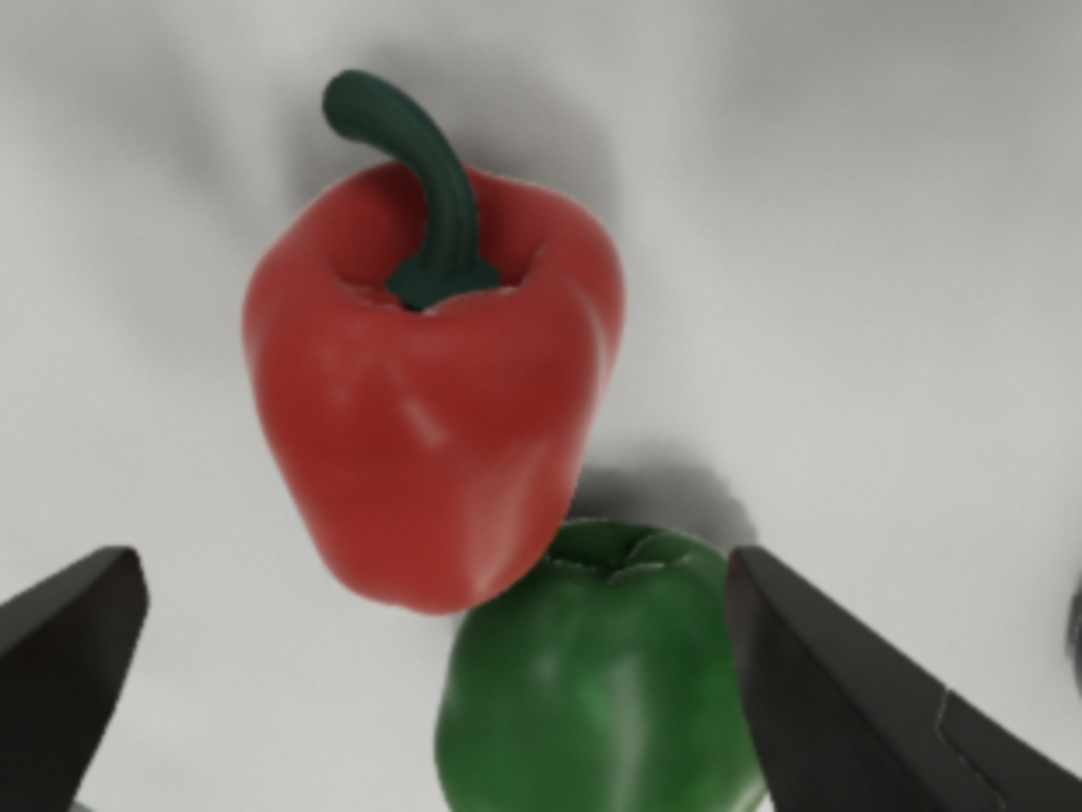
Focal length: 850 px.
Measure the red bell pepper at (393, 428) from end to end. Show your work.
Actual size ≈ 7.2 cm
Opposite edges: (334, 577), (496, 175)
Apparent size = √((496 - 334)² + (577 - 175)²) = 433 px
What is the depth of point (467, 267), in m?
0.13
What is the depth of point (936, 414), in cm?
19.1
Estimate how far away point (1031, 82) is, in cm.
14.7
